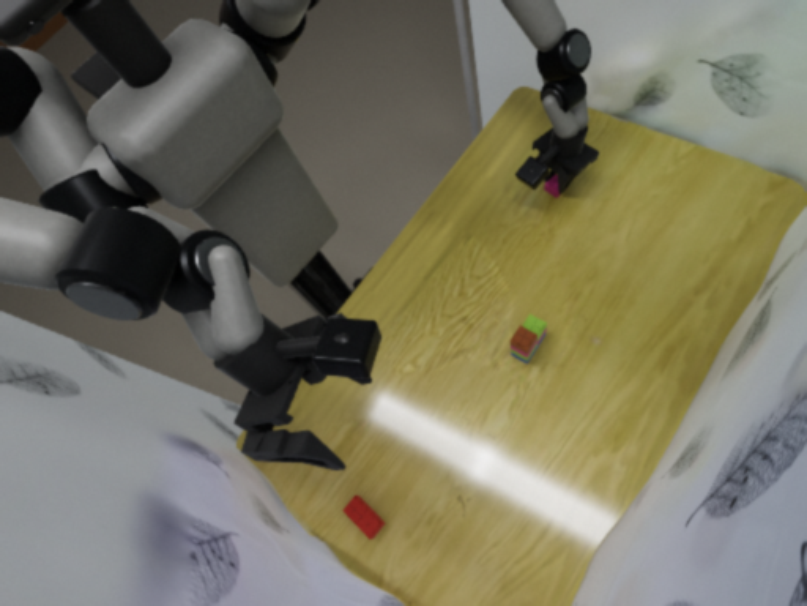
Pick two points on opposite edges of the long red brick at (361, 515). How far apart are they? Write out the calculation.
True size ≈ 6.6 cm
Endpoints: (348, 502), (378, 531)
Apparent size = √((378 − 348)² + (531 − 502)²) = 42 px
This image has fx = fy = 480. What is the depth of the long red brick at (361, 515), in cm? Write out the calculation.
Distance = focal length × true size / apparent size = 480 × 6.6 / 42 = 75.4 cm
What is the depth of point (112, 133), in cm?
52.0
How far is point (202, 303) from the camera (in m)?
0.37
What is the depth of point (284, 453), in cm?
38.7
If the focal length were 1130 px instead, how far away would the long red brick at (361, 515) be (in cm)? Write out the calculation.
Distance = focal length × true size / apparent size = 1130 × 6.6 / 42 = 177.6 cm
